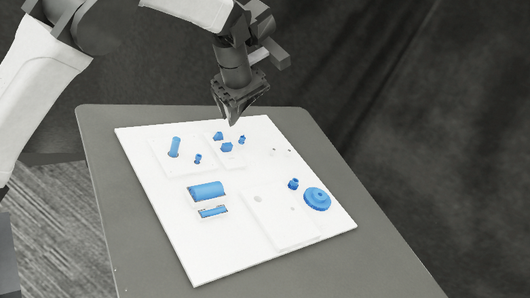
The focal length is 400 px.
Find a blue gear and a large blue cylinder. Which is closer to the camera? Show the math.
Blue gear: at (320, 199), depth ≈ 84.5 cm
Large blue cylinder: at (206, 189), depth ≈ 73.4 cm
Depths: 73.4 < 84.5
Answer: large blue cylinder
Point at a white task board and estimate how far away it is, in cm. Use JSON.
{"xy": [269, 231], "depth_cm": 73.9}
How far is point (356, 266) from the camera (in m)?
0.783
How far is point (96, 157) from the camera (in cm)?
75.0
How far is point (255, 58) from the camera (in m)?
0.767
